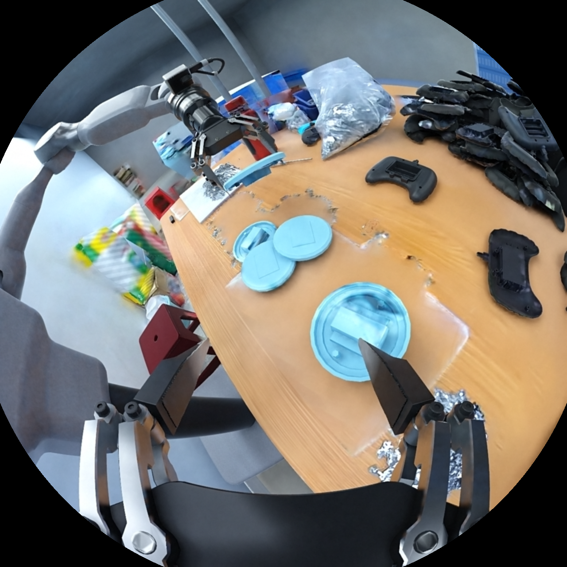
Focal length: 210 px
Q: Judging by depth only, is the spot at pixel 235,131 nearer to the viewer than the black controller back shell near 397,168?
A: yes
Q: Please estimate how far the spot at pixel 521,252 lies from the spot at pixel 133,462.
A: 37.2 centimeters
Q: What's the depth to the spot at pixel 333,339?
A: 17.8 centimeters
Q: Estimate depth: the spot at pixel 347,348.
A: 17.1 centimeters
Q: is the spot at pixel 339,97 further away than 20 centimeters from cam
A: yes
